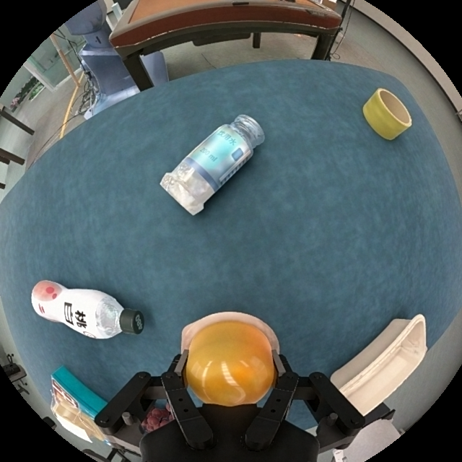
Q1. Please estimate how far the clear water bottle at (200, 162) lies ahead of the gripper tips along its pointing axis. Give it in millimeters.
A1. Still 18 mm.

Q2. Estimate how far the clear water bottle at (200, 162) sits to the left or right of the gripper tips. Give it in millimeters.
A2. It's 29 mm to the left.

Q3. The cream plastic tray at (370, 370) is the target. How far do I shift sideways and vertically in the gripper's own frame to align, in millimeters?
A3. Move 179 mm to the right and 64 mm down.

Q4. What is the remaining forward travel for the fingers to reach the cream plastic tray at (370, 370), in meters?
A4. Approx. 0.006 m.

